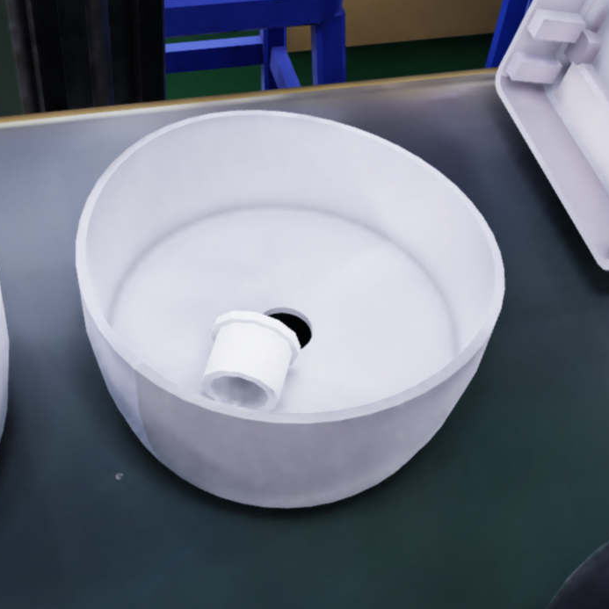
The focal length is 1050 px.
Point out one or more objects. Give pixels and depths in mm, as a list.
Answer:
- white flanged connector [252, 360]: 262 mm
- white cup [347, 273]: 311 mm

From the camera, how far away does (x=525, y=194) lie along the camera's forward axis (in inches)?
14.49

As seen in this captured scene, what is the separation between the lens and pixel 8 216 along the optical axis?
340 mm

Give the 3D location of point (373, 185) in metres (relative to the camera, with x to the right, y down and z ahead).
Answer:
(0.021, -0.035, 0.312)

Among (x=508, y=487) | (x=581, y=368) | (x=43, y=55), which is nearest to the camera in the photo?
(x=508, y=487)

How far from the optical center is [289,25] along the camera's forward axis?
106.1 centimetres

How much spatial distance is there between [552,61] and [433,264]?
115 mm

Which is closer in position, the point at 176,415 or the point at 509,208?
the point at 176,415

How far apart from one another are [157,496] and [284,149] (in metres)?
0.11

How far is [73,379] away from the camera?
301 millimetres

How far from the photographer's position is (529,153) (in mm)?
383

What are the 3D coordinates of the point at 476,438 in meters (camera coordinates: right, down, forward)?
(0.049, 0.038, 0.300)

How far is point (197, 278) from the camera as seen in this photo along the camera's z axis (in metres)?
0.30

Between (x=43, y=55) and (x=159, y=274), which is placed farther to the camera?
(x=43, y=55)

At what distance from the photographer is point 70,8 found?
0.65 meters

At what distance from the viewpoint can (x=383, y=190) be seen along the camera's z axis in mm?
312

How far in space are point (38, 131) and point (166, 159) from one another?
0.305ft

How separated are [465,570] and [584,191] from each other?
0.470 ft
